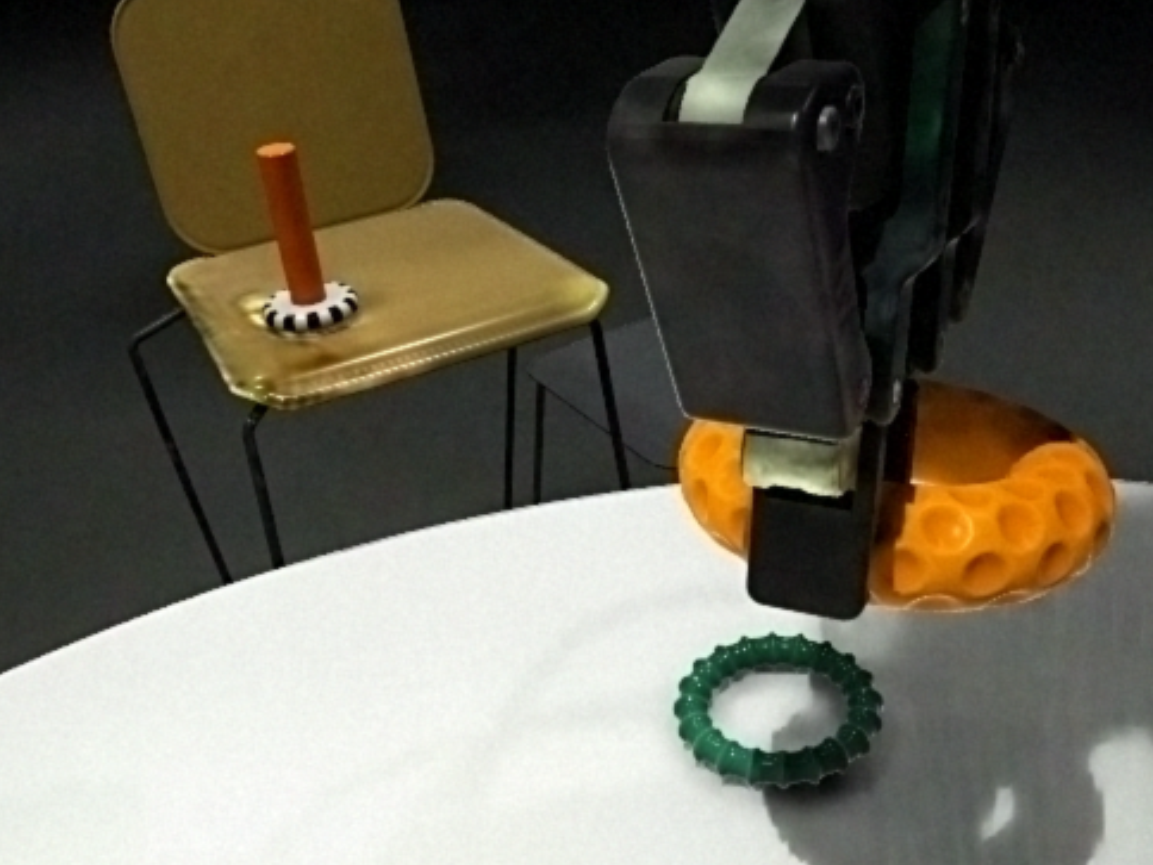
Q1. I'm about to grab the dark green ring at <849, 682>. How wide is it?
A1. approximately 6.3 centimetres

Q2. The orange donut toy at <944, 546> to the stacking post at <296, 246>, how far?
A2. approximately 126.9 centimetres

